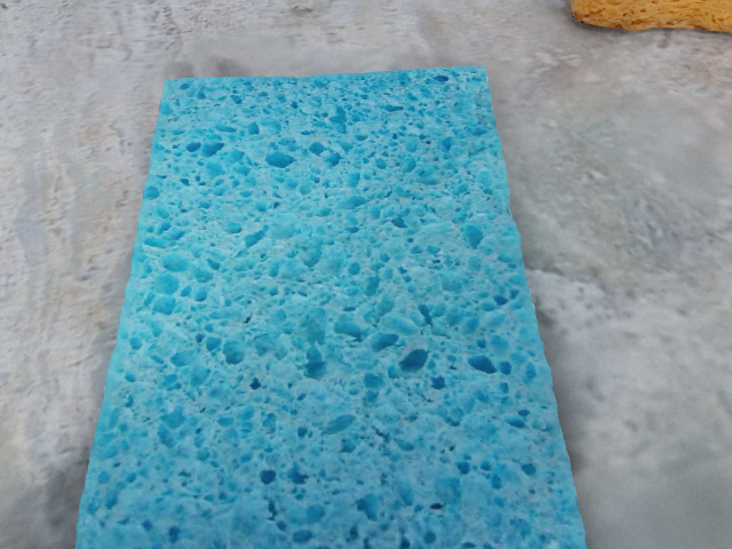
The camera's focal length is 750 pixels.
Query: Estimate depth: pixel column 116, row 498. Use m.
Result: 0.114 meters
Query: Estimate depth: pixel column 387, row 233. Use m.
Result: 0.145 meters
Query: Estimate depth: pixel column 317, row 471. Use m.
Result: 0.117 meters
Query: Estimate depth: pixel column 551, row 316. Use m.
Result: 0.152 meters
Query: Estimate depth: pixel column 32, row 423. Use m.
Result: 0.140 meters
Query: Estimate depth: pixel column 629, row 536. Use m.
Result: 0.125 meters
